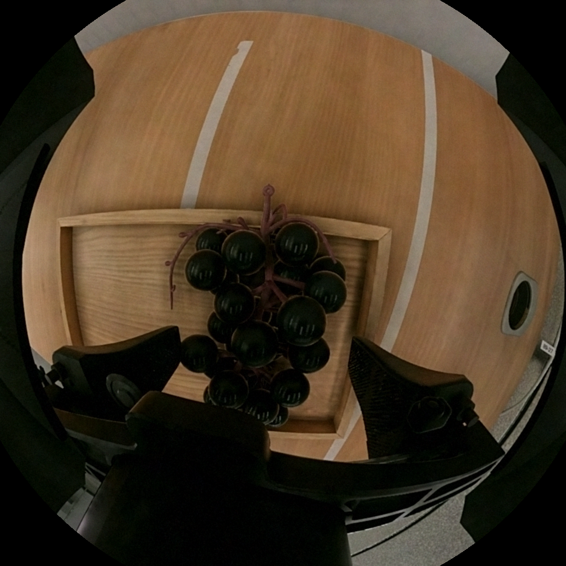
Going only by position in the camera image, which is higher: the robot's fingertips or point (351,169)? Point (351,169)
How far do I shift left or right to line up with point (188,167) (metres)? 0.056 metres left
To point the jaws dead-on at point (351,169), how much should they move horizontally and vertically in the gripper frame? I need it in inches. 2.2 inches right; 4.1 inches up
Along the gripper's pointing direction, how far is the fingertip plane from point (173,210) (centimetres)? 1.2 centimetres
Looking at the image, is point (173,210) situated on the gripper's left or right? Left
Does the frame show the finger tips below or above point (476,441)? Above
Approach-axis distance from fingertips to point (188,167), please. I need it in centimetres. 4.0 centimetres
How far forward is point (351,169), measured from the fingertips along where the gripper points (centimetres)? 3.9 centimetres
